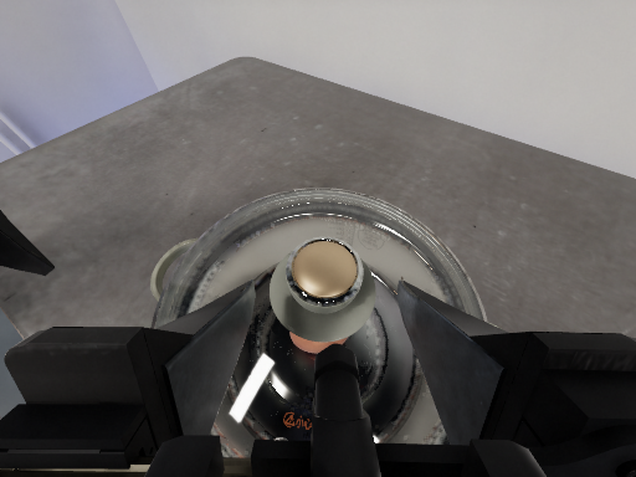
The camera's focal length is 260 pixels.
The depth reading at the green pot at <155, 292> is 21 centimetres.
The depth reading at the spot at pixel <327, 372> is 5 centimetres.
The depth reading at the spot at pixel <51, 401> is 6 centimetres.
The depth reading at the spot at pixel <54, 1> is 87 centimetres.
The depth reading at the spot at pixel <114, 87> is 112 centimetres.
